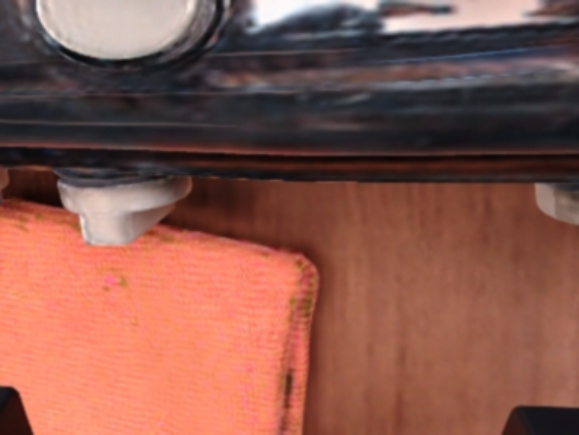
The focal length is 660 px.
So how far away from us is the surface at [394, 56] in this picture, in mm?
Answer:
91
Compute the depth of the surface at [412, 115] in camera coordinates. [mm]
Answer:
90
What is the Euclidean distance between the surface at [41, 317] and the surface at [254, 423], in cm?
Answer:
6.2
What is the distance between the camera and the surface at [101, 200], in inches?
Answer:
4.8
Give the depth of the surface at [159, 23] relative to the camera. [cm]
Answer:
9.3
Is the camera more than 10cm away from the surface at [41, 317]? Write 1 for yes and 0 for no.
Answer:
1
